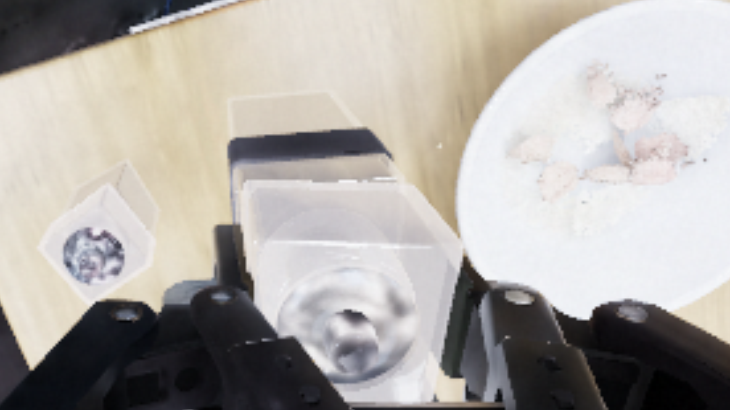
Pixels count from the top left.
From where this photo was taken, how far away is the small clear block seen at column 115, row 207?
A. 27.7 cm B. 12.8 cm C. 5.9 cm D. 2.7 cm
A
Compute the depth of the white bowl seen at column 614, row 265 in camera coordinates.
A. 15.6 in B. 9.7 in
A
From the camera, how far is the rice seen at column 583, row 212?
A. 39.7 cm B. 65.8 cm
A
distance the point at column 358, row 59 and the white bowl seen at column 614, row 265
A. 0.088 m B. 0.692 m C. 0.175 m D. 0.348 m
C
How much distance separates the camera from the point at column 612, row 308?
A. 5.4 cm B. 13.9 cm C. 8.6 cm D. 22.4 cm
B
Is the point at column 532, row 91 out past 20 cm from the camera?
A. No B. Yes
B
